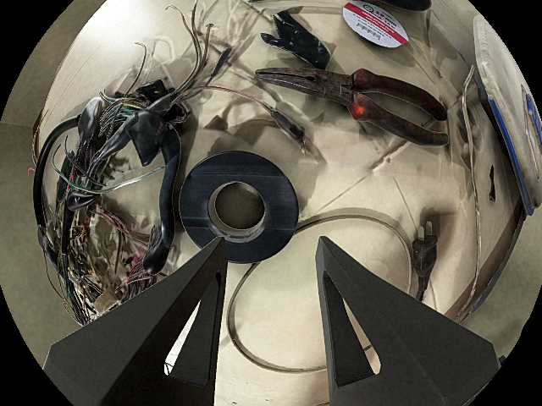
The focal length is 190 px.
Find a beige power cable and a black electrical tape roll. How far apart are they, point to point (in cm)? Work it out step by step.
Beige power cable: at (312, 371), depth ≈ 14.7 cm
Black electrical tape roll: at (192, 209), depth ≈ 11.4 cm
Difference in the image plane ≈ 19.6 cm
Depth difference = 14.7 - 11.4 = 3.3 cm
Total distance = sqrt(difference in the image plane^2 + depth difference^2) = sqrt(19.6^2 + 3.3^2) = 19.9 cm
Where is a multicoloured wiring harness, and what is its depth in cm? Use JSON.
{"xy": [99, 114], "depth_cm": 10.5}
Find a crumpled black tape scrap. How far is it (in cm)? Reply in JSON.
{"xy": [284, 29], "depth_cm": 10.7}
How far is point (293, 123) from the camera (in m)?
0.118
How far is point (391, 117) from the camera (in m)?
0.107
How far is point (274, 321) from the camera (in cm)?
14.3
